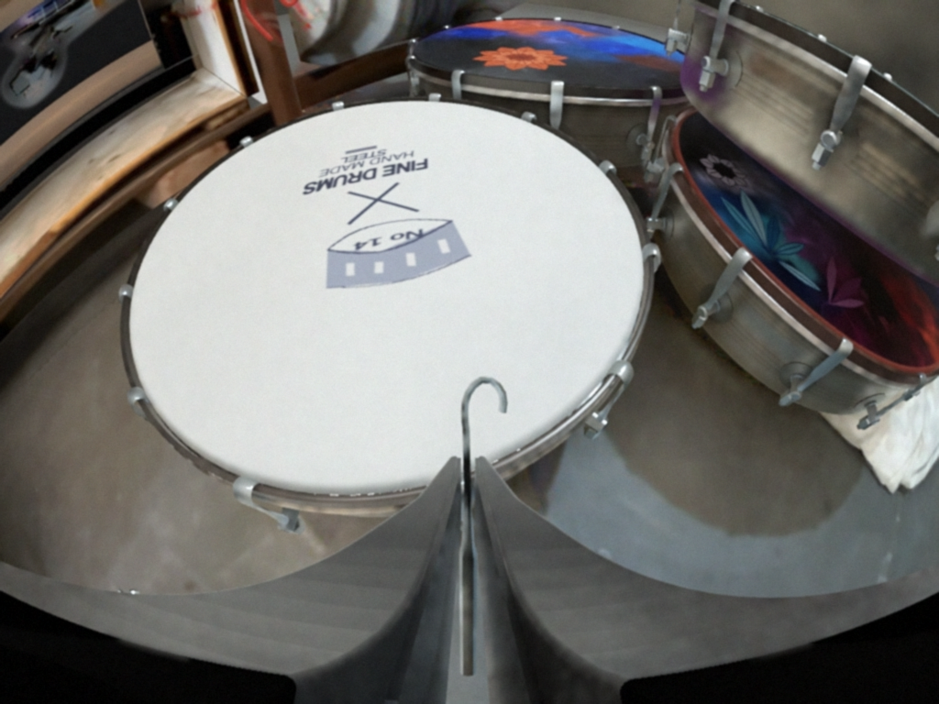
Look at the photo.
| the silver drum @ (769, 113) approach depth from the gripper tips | 196 mm. |
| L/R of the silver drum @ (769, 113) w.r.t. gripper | Right. |
